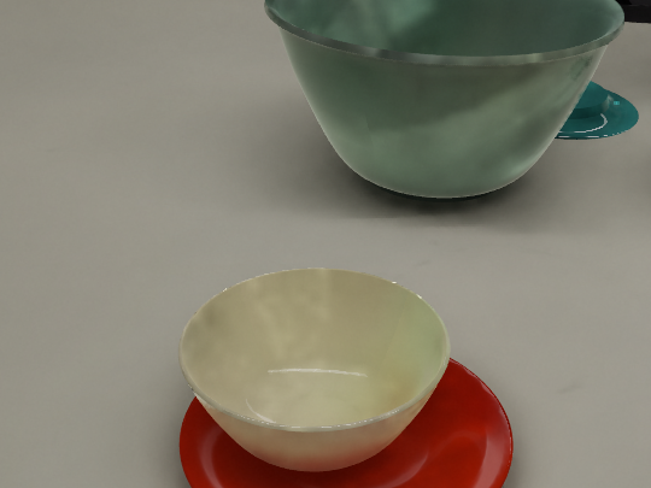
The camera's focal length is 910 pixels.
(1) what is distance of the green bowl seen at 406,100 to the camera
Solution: 37.6 centimetres.
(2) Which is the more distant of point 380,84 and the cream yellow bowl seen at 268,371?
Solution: Point 380,84.
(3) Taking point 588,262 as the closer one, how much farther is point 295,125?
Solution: 13.0 centimetres.
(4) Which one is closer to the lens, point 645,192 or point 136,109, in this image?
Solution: Point 645,192.
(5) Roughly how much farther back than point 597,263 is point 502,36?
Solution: 10.2 centimetres.
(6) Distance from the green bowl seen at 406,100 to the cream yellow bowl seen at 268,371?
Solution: 13.5 centimetres.
